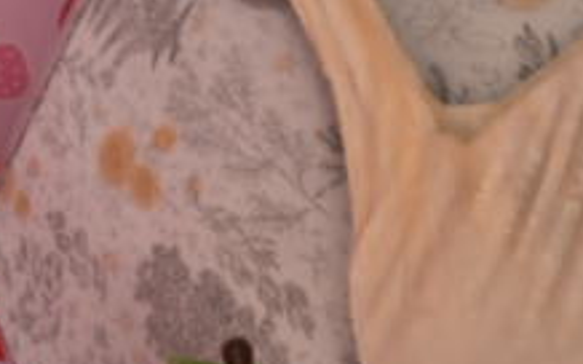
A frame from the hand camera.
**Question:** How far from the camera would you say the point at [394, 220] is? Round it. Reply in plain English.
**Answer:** The distance from the camera to the point at [394, 220] comes out to 26 cm.

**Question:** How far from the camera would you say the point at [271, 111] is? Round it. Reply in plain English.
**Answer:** The distance from the camera to the point at [271, 111] comes out to 35 cm.

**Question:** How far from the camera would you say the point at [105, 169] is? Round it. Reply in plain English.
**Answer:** The distance from the camera to the point at [105, 169] comes out to 44 cm.

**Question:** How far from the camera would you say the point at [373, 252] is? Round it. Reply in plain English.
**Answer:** The distance from the camera to the point at [373, 252] comes out to 26 cm.

